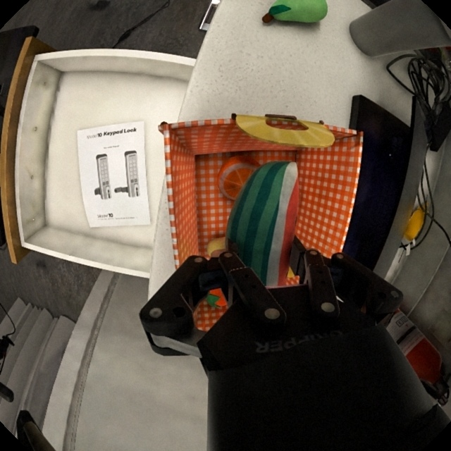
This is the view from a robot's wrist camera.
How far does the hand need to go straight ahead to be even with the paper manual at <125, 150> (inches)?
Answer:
approx. 9.0 inches
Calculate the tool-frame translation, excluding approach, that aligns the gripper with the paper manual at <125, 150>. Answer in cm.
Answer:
22.4 centimetres left / 8.5 centimetres up
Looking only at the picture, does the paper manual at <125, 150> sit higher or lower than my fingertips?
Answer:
higher
